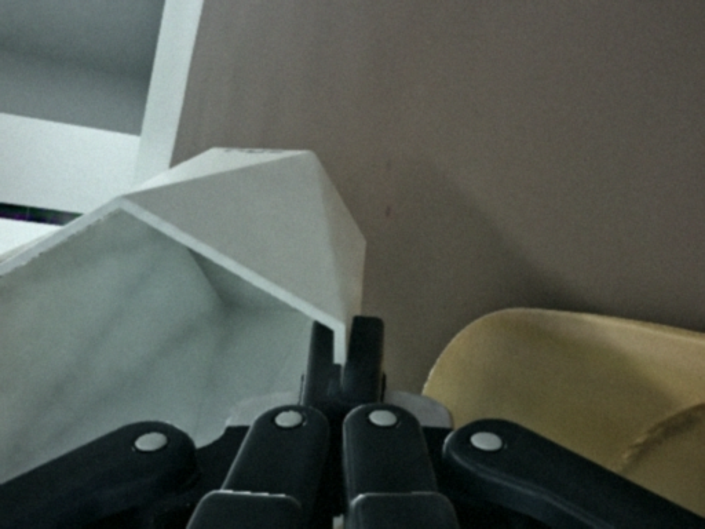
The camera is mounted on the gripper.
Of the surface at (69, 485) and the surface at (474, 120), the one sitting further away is the surface at (474, 120).
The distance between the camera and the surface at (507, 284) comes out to 25.7 cm.
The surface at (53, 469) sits 9.5 cm from the camera.
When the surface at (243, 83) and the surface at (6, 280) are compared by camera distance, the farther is the surface at (243, 83).
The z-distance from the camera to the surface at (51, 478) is 9.3 cm.
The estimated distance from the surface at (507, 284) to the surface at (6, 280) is 16.8 cm.
